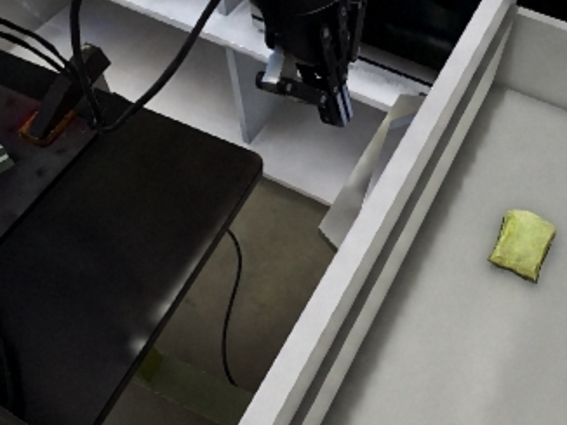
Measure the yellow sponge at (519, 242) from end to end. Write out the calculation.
Actual size ~ 4.8 cm
Endpoints: (499, 235), (547, 253)
Size in pixels = sqrt((547 - 499)**2 + (253 - 235)**2) = 51 px
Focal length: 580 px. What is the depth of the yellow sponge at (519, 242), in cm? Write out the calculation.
Depth = focal length * actual size / size in pixels = 580 * 4.8 / 51 = 54.6 cm
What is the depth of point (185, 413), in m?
1.117
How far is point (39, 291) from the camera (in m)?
0.441
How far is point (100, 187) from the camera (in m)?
0.497
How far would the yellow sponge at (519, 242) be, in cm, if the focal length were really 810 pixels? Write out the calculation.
Depth = focal length * actual size / size in pixels = 810 * 4.8 / 51 = 76.2 cm
